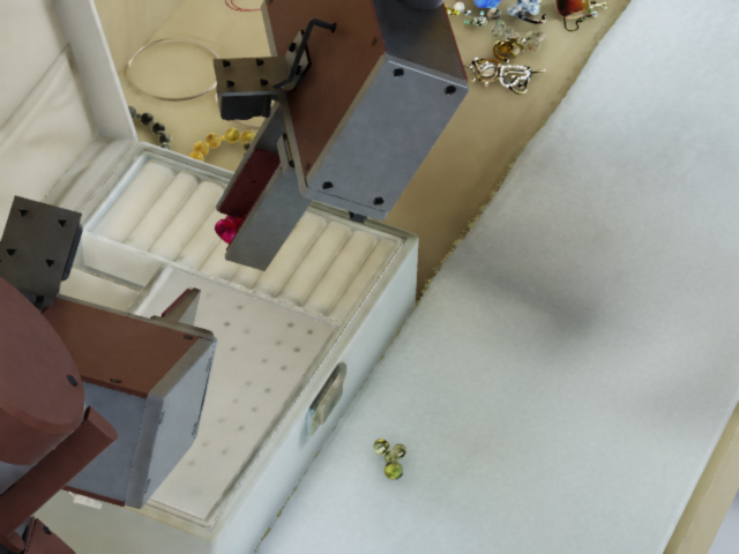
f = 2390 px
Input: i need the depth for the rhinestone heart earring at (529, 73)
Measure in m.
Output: 1.44 meters.
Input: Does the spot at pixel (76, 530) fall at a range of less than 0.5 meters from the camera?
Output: No.
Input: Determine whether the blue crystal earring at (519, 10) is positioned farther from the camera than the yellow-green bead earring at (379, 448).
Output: Yes.
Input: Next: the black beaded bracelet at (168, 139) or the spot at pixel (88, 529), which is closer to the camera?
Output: The spot at pixel (88, 529).
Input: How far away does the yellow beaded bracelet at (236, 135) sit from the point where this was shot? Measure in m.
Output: 1.39 meters.
